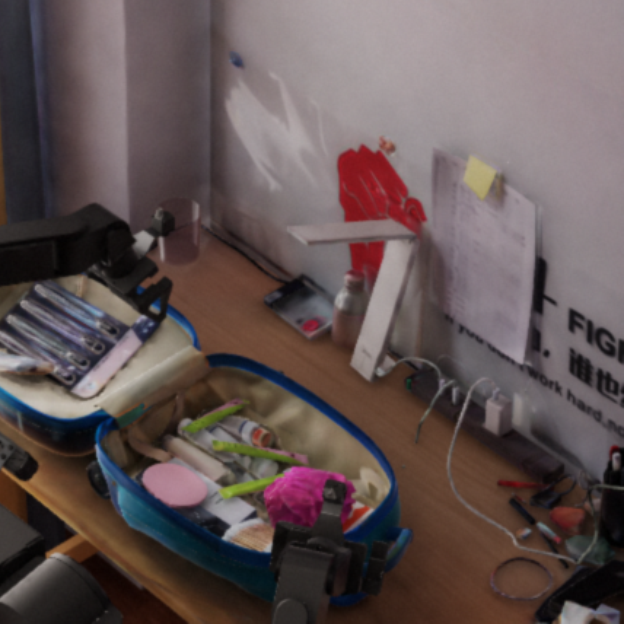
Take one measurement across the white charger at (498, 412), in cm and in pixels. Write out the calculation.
Actual size ≈ 6.2 cm
Edges: (497, 435), (500, 393)
Apparent size = sqrt((500 - 497)^2 + (435 - 393)^2) = 42 px
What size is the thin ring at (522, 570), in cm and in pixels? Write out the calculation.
Actual size ≈ 8.6 cm
Edges: (494, 570), (552, 590)
Apparent size = sqrt((552 - 494)^2 + (590 - 570)^2) = 61 px
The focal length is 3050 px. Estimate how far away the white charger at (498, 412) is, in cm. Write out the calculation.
Depth = focal length * actual size / apparent size = 3050 * 6.2 / 42 = 450.2 cm
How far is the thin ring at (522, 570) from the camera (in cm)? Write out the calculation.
Depth = focal length * actual size / apparent size = 3050 * 8.6 / 61 = 430.0 cm
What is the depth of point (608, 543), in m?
4.296
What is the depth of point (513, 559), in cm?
426.8
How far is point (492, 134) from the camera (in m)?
4.244
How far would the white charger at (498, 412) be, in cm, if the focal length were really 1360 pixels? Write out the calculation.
Depth = focal length * actual size / apparent size = 1360 * 6.2 / 42 = 200.8 cm
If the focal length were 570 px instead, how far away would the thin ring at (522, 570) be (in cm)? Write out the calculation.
Depth = focal length * actual size / apparent size = 570 * 8.6 / 61 = 80.4 cm
